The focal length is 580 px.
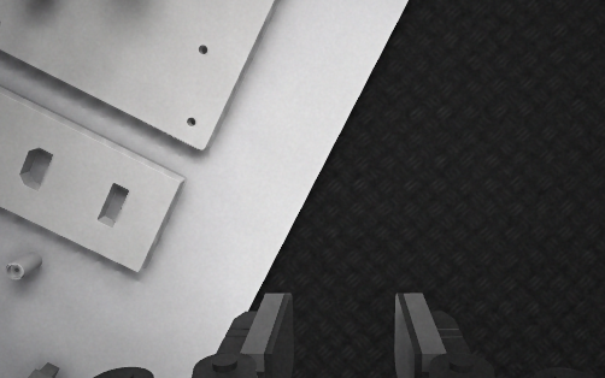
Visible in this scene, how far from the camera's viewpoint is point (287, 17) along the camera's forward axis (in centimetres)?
25.1

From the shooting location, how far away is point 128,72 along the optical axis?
0.251m

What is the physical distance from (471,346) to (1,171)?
0.767 feet

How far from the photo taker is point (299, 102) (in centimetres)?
25.7

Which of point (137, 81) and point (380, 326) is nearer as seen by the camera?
point (137, 81)

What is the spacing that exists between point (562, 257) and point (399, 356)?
160 mm

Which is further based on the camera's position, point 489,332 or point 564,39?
point 489,332

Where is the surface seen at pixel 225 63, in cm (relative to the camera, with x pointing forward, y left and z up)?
(24.8, 3.2, 5.3)

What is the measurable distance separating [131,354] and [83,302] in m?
0.034

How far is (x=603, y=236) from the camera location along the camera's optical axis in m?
0.265

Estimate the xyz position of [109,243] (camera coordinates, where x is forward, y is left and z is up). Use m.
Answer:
(0.267, 0.088, -0.025)

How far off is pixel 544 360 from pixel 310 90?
0.575 feet

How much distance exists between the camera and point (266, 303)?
0.144m

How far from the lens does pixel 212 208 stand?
0.270m

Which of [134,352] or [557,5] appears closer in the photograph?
[557,5]

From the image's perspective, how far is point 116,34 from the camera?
24.9cm

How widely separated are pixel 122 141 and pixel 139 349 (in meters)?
0.102

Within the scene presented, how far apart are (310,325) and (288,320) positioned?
142 millimetres

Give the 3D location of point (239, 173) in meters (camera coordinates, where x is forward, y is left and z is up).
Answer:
(0.266, 0.029, 0.007)

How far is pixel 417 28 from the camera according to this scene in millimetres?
253

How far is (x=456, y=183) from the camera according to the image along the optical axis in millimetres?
266
